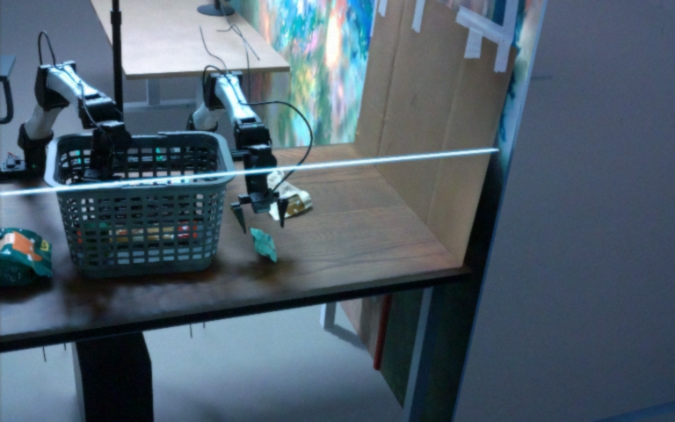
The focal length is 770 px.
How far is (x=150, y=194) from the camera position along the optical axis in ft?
5.911

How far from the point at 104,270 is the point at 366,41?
1.250 meters

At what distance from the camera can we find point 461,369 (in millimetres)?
2263

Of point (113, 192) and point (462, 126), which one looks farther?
point (462, 126)

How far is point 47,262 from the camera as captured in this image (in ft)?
6.289

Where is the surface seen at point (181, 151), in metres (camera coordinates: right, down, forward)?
(-0.414, -0.157, 2.051)

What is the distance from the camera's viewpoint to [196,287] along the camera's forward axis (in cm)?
191.5

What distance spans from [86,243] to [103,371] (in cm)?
46.6

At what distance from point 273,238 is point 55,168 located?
609 mm

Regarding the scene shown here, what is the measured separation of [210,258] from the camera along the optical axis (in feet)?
6.464

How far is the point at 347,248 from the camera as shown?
7.014 ft

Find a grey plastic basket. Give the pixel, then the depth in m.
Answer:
[162, 254], 1.907 m

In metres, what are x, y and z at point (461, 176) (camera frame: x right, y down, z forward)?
(0.335, -0.093, 2.081)

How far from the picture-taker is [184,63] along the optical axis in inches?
132.06

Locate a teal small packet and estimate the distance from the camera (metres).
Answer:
(260, 244), 2.023 metres

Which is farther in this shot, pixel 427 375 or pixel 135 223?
pixel 427 375

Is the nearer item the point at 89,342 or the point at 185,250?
the point at 185,250

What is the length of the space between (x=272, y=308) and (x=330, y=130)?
131.2cm

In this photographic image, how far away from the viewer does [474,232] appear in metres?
2.117
